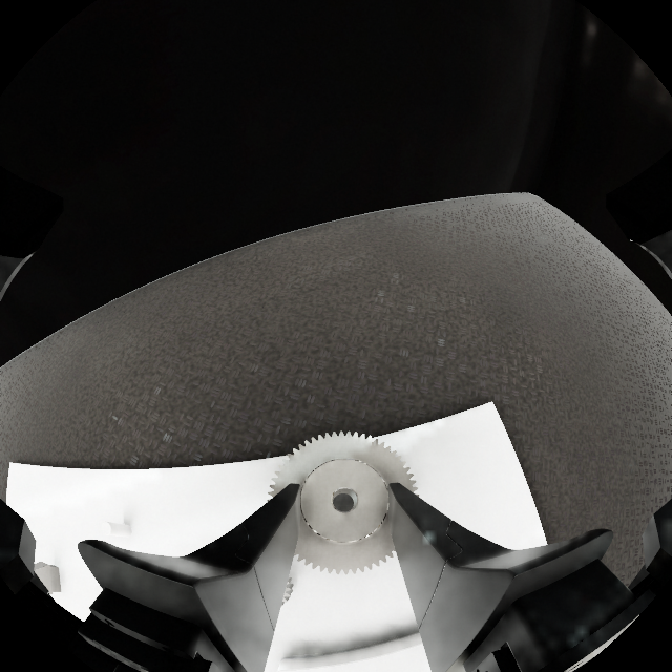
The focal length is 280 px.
Check whether the distance from the camera to the spot at (185,489) exceeds 20 centimetres.
nope
How much is the distance from the large grey round gear at (331,533) to the spot at (185,489) in cm? Round it.
9 centimetres
Depth estimate for the large grey round gear at (331,533), please. In cm, please. Round it.
9 centimetres
